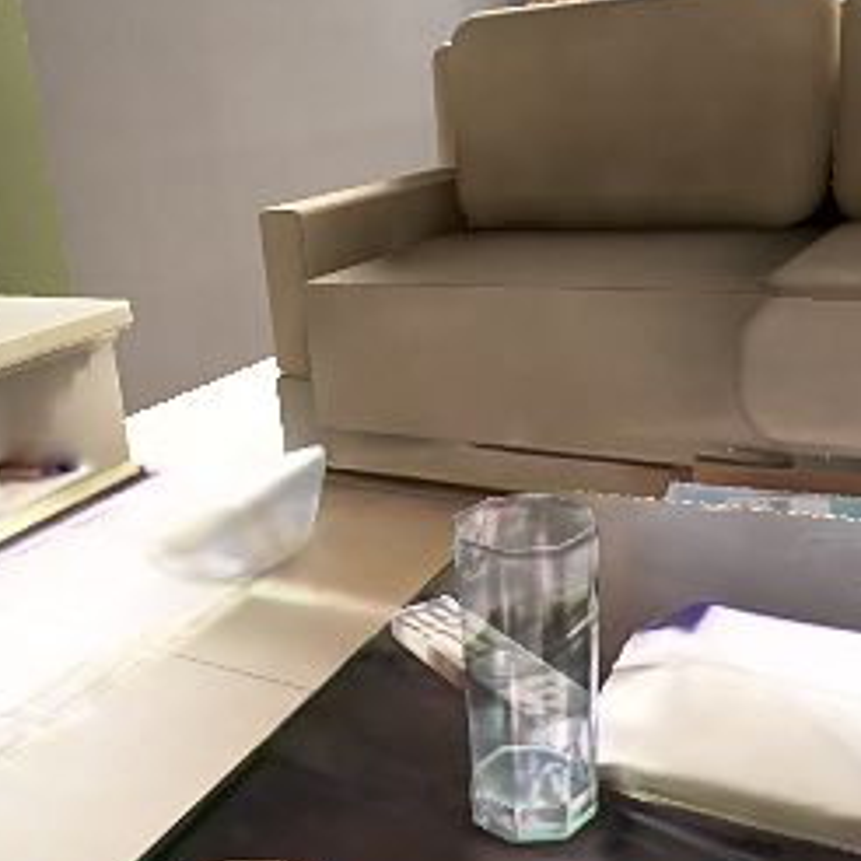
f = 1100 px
Please work out how wide the clear drinking glass is. Answer in centimeters. Just the number.

5.8

Please, the length of the clear drinking glass (centimeters)? Just the number.

15.9

How far into the scene is the clear drinking glass, counting from the camera (centimeters)? Just the number.

46.1

